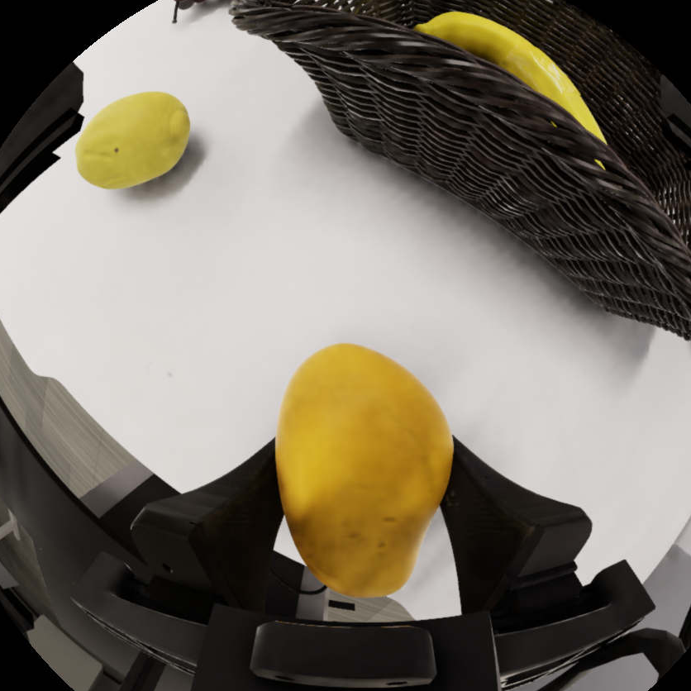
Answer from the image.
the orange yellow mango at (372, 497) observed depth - 78 mm
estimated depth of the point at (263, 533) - 77 mm
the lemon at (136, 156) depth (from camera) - 108 mm
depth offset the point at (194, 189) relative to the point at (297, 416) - 69 mm
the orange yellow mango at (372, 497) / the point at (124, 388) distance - 176 mm
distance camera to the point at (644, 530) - 154 mm
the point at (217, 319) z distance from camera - 153 mm
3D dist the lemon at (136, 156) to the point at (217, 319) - 107 mm
